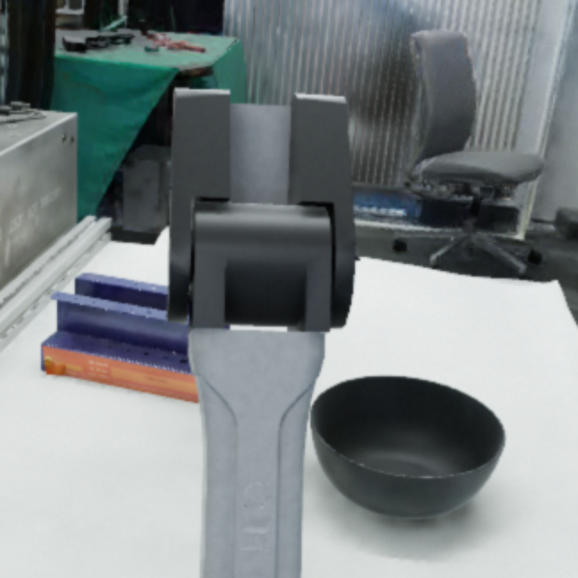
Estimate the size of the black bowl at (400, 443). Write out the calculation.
Physical size ≈ 16.6 cm
Edge pixels: (314, 446), (504, 446)
Size in pixels = 504 − 314 = 190 px
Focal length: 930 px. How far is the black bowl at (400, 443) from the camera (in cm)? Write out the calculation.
Distance from the camera = focal length × physical size / size in pixels = 930 × 16.6 / 190 = 81.3 cm
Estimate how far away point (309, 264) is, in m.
0.445
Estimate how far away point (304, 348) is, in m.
0.445
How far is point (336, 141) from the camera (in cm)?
47.1
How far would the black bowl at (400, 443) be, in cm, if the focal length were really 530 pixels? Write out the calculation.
Distance from the camera = focal length × physical size / size in pixels = 530 × 16.6 / 190 = 46.3 cm
